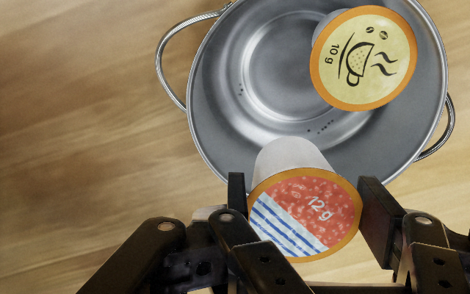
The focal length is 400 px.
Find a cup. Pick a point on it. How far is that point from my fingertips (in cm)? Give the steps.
Where the fingertips would meet: pixel (298, 192), depth ≈ 17.4 cm
Cup: pixel (377, 49), depth ≈ 18.2 cm
Ahead = object depth - fingertip depth = 18.2 - 17.4 = 0.8 cm
Right of the fingertips ≈ 3.8 cm
Down from the fingertips ≈ -6.5 cm
Distance = sqrt(ahead^2 + right^2 + down^2) = sqrt(0.8^2 + 3.8^2 + (-6.5)^2) = 7.6 cm
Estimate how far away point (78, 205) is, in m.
0.282
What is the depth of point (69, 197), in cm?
27.8
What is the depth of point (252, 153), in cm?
24.6
